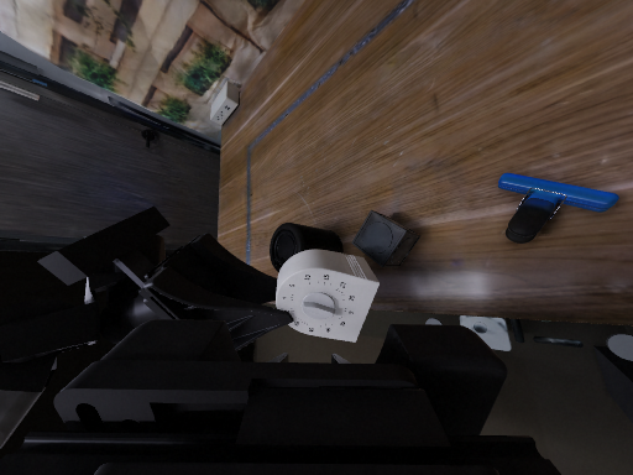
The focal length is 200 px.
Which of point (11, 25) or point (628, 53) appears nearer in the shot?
point (628, 53)

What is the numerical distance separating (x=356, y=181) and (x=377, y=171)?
39 millimetres

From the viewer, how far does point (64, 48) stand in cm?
57.6

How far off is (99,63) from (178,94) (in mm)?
200

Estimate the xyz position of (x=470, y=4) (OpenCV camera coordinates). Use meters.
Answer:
(0.198, -0.299, 0.263)

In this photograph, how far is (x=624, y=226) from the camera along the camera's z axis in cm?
16.9

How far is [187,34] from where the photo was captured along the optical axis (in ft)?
1.810

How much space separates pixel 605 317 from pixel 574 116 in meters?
0.182

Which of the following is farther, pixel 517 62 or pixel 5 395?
pixel 517 62

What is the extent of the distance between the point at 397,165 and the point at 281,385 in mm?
329

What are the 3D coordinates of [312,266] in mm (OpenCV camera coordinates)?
(-4, 26, 180)

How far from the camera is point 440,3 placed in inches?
11.35

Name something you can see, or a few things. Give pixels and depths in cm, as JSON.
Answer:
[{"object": "dark grey block", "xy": [382, 229], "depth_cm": 25.6}, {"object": "white arched block", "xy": [331, 277], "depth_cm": 18.0}, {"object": "white box", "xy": [230, 90], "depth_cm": 70.4}]

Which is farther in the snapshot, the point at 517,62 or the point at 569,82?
the point at 517,62

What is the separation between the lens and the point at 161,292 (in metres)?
0.160

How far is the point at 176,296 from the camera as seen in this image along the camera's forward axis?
0.540ft

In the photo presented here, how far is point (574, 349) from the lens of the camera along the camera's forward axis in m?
0.710

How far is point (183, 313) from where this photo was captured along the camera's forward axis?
17.7 cm
